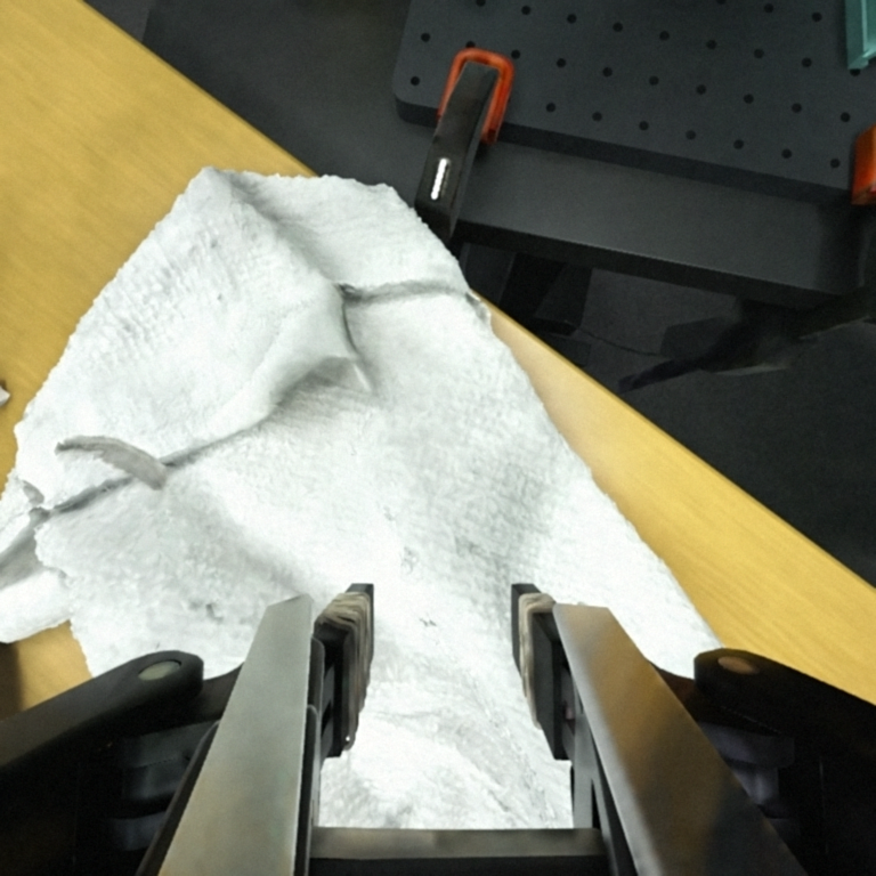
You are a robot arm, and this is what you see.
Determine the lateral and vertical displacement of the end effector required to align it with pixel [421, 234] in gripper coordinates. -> 0.9 cm left, then 14.1 cm up
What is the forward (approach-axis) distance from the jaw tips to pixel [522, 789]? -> 3.5 cm
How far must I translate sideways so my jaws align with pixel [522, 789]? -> 3.1 cm right
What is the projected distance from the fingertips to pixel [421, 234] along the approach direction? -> 3.3 cm
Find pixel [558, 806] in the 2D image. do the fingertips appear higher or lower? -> higher
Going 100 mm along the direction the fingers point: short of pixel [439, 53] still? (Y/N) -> N
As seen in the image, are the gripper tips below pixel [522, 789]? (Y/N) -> N
